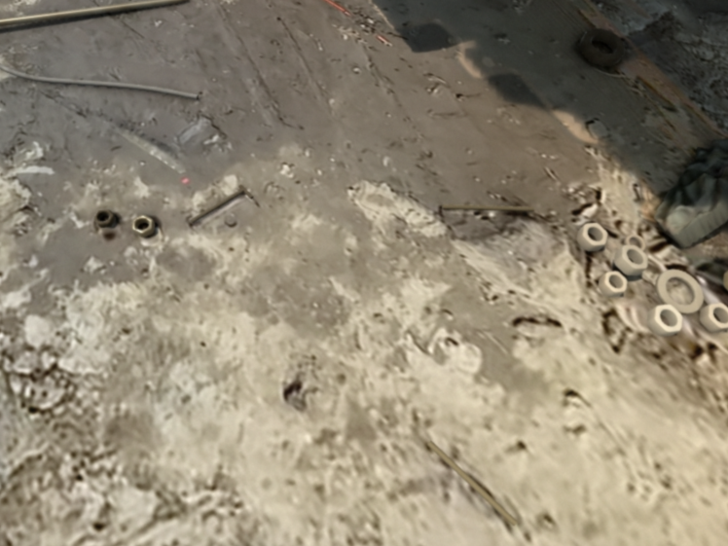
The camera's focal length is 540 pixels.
[INFO] true distance the dark washer at <608, 36> to the long thin curved strand at <131, 85>: 56.7 centimeters
[INFO] more remote of point <71, 280> and the long thin curved strand at <131, 85>: The long thin curved strand at <131, 85>
[INFO] straight-line distance point <132, 103> to point <261, 285>: 24.3 centimeters
[INFO] deeper of point <261, 285> and the dark washer at <608, 36>: The dark washer at <608, 36>
[INFO] distance between point <623, 513> and point <182, 533>: 34.7 centimeters
